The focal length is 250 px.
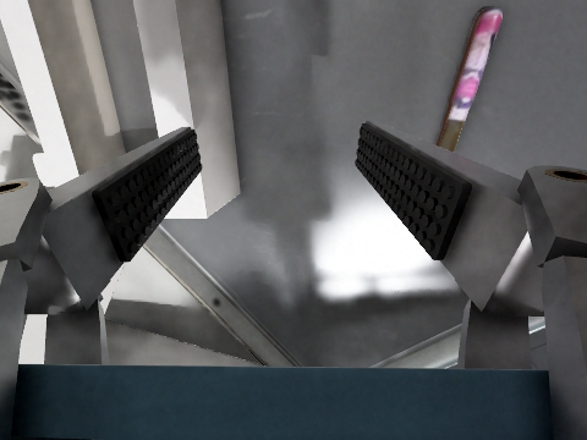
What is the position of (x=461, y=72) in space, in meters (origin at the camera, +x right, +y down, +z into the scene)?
(0.121, -0.109, 0.200)

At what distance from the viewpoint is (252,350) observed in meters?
0.28

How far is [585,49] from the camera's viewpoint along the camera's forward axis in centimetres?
19.6

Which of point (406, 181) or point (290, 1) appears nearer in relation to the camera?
point (406, 181)

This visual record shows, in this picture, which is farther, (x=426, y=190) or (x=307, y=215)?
(x=307, y=215)

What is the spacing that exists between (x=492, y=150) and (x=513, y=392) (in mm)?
254

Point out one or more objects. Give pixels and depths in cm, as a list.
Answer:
- brush (468, 72): 19.7 cm

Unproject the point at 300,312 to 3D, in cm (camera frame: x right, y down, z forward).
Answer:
(0.4, 10.4, 28.7)

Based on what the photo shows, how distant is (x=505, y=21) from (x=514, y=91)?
0.05m

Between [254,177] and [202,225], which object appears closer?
[254,177]

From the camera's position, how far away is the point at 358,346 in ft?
0.96

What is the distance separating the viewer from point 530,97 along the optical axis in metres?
0.21

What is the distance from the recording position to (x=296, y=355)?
30.7 cm

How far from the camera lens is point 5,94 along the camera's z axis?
22.2 cm

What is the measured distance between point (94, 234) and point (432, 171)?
0.264 feet

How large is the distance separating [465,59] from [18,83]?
16.12 inches

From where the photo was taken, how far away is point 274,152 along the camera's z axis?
0.766ft

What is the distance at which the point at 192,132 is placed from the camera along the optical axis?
0.11m
